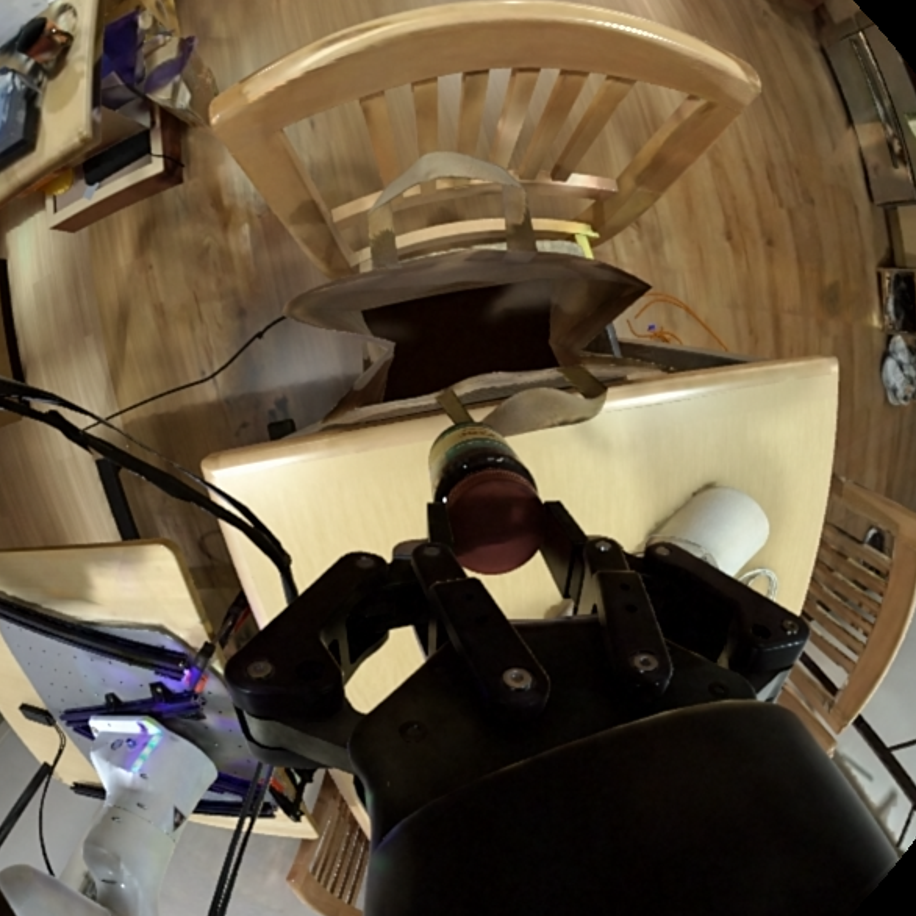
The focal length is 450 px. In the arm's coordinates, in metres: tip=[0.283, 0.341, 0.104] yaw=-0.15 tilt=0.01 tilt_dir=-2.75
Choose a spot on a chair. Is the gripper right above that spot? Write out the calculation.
Chair: at (440, 49)
Spot straight below the gripper: (471, 464)
Offset right in the picture ≈ -0.009 m
Offset up in the picture ≈ 0.294 m
Picture right, in the arm's axes = (cos(yaw), sin(yaw)) = (cos(-0.15), sin(-0.15)) = (0.989, -0.149)
Picture up, in the arm's axes = (-sin(yaw), cos(yaw)) = (0.149, 0.989)
Move = offset right × picture right + offset up × picture up = -0.009 × (0.989, -0.149) + 0.294 × (0.149, 0.989) = (0.035, 0.292) m
Target = tip + move = (0.283, 0.341) + (0.035, 0.292) = (0.318, 0.633) m
Length of the move = √(0.035² + 0.292²) = 0.294 m
Lined up (within 0.02 m)? 0.294 ≥ 0.02, so no
